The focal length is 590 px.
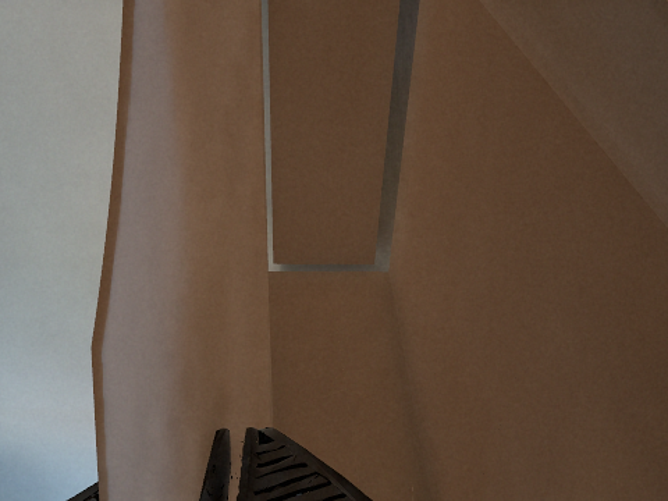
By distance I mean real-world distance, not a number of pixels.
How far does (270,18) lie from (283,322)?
145 millimetres

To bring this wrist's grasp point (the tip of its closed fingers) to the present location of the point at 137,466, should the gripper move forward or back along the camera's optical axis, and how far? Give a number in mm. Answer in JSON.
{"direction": "back", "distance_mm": 76}

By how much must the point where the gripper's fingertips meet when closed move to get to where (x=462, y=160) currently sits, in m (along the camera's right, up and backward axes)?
(0.058, 0.063, -0.089)

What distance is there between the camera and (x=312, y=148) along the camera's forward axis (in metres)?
0.296

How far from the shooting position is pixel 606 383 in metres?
0.106

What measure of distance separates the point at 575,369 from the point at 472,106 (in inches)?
3.64

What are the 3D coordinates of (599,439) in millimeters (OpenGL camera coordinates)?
(48, -34, -109)

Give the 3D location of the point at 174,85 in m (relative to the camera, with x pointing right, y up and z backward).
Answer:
(-0.007, 0.008, -0.026)

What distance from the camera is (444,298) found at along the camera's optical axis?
21.3cm

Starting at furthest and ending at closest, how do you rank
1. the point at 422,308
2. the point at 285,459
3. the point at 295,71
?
the point at 295,71 > the point at 422,308 > the point at 285,459

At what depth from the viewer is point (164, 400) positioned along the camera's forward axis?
0.037 meters

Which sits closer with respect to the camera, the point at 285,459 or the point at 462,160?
the point at 285,459

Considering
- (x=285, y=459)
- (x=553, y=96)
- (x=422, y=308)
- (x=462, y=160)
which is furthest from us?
(x=422, y=308)

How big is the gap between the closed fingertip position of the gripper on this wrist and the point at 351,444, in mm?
124

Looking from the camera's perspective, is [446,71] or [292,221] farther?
[292,221]

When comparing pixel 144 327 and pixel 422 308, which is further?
pixel 422 308

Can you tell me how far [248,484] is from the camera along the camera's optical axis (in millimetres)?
80

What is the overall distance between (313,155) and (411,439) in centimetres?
14.4

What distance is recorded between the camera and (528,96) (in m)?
0.138

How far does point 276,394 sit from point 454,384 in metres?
0.091

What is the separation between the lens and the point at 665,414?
0.294ft

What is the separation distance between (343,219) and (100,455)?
0.302m

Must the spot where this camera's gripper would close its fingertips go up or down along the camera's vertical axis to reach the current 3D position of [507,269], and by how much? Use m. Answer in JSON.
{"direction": "up", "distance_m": 0.029}

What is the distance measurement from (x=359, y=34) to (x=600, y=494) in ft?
0.707

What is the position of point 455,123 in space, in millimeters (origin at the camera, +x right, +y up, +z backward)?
(41, 43, -201)

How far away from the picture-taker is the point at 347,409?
9.25 inches

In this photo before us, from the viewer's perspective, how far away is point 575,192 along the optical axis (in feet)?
0.381
